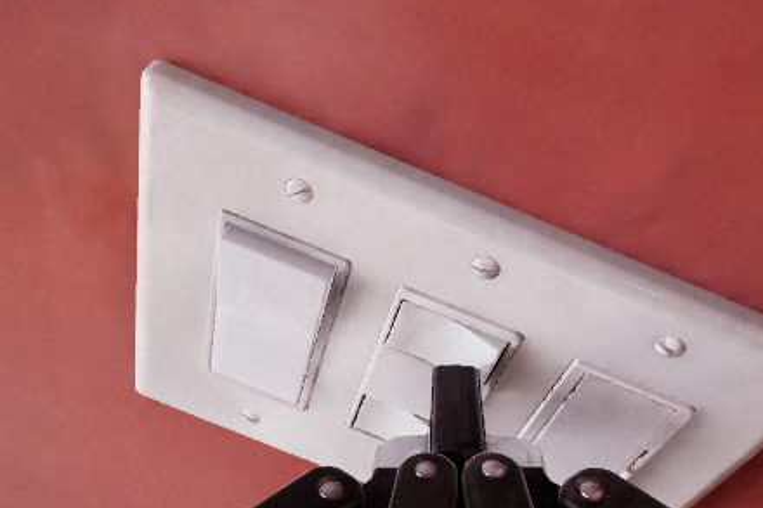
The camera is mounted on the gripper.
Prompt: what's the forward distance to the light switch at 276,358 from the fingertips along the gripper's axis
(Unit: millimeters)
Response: The along-axis distance from the fingertips to the light switch at 276,358 works out to 20 millimetres.

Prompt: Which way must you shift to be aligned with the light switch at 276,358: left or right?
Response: To reach the light switch at 276,358, the hand has to go left.

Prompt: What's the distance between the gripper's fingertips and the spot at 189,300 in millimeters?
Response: The straight-line distance between the gripper tips and the spot at 189,300 is 77 millimetres.

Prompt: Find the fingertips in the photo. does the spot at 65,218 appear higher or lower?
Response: The spot at 65,218 is higher in the photo.

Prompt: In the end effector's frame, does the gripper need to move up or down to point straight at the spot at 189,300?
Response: To aim directly at the spot at 189,300, the end effector must shift, in its own frame, up.

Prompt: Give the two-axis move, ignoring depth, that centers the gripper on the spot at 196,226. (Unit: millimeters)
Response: In the wrist camera view, aligning the jaws with the spot at 196,226 takes a move of 64 millimetres left and 41 millimetres up.

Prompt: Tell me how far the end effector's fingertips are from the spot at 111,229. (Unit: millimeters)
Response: Measured at the fingertips, my distance to the spot at 111,229 is 104 millimetres.

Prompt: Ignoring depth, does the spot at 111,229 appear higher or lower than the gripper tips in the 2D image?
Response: The spot at 111,229 is higher in the 2D image.

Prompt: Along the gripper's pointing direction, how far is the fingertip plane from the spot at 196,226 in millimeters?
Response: Counting only the direction the gripper points, the spot at 196,226 is ahead of the jaw tips by 13 millimetres.

